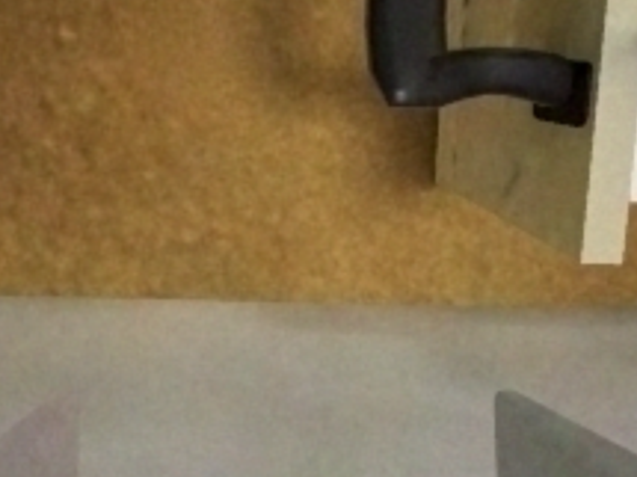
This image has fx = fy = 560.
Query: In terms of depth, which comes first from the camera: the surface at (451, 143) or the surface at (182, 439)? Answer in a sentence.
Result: Comparing how far the surface at (451, 143) and the surface at (182, 439) are from the camera, the nearer is the surface at (182, 439).
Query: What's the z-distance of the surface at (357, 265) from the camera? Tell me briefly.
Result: The surface at (357, 265) is at a depth of 0.413 metres.
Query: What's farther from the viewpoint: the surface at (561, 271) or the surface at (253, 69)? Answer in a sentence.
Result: Comparing how far the surface at (561, 271) and the surface at (253, 69) are from the camera, the farther is the surface at (561, 271).
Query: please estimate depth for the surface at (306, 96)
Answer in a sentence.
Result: The surface at (306, 96) appears at a camera distance of 0.372 metres.
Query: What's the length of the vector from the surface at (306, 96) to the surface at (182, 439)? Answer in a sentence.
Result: distance from the surface at (306, 96) to the surface at (182, 439) is roughly 0.226 metres
